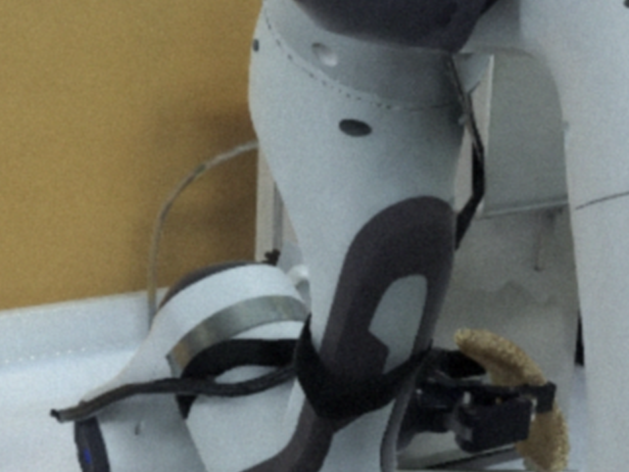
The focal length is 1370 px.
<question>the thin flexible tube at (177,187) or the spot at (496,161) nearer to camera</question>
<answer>That's the spot at (496,161).</answer>
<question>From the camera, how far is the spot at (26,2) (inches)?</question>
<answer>The depth is 49.0 inches.</answer>
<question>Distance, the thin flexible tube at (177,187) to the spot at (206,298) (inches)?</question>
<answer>Roughly 20.2 inches in a straight line.</answer>
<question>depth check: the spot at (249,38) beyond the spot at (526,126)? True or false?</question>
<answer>true</answer>
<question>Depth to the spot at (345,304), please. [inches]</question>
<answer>I'd say 25.7 inches.</answer>
